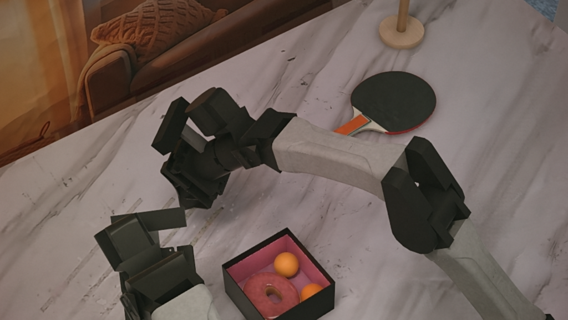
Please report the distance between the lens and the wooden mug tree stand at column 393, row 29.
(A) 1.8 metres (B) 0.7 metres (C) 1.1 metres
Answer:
A
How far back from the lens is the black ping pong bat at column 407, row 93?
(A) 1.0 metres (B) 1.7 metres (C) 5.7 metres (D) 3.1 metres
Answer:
B
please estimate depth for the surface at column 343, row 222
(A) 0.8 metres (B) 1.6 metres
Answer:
B
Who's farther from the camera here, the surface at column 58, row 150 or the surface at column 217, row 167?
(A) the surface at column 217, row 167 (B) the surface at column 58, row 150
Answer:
B
